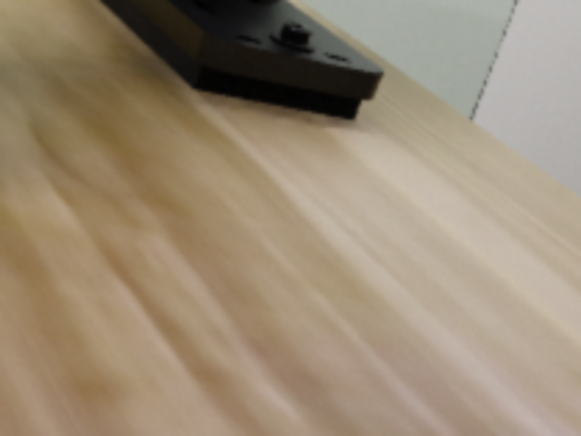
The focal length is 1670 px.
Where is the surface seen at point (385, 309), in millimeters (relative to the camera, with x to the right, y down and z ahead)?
(23, 22, 411)

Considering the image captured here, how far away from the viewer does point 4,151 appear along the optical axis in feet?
1.399

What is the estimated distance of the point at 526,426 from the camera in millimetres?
372

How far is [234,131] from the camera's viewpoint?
517mm

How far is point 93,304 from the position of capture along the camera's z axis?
0.353m

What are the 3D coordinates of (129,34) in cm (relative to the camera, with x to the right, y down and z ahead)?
(-5.7, -6.6, 59.2)

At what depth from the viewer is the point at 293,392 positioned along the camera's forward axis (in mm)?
346

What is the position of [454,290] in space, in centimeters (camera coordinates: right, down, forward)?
(4.2, 1.9, 44.3)

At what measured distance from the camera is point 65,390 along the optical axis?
31.0 cm

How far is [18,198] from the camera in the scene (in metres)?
0.397

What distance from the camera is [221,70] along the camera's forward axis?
54.0cm

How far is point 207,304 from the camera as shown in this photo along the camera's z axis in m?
0.375
